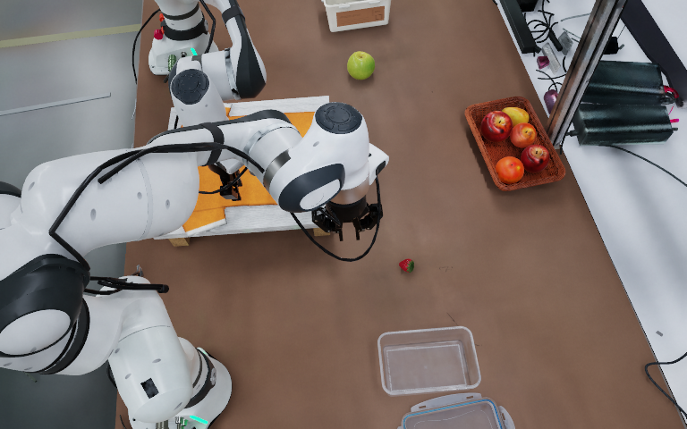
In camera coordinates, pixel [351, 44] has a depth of 5.6 ft.
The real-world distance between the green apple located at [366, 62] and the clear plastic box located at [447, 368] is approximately 3.0 ft.
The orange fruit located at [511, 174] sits 4.5 ft from the camera.
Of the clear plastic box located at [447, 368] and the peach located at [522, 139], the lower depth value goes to the clear plastic box.
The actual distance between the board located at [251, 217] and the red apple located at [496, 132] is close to 2.3 ft.
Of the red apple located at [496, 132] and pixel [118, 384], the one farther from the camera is the red apple located at [496, 132].
